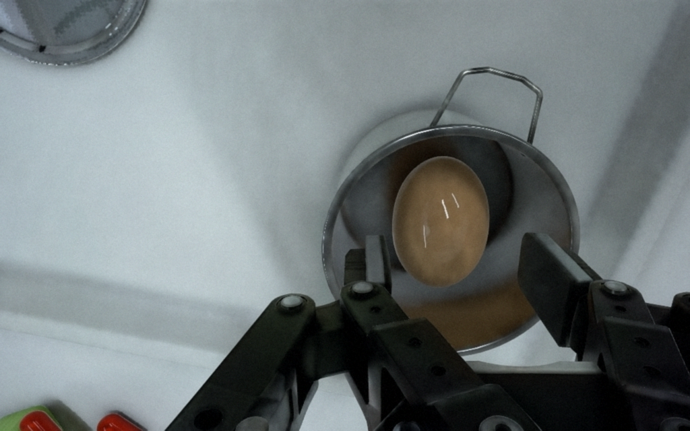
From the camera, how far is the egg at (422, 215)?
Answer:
roughly 19.4cm
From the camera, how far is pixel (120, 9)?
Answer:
roughly 20.5cm
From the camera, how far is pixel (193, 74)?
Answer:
roughly 21.6cm
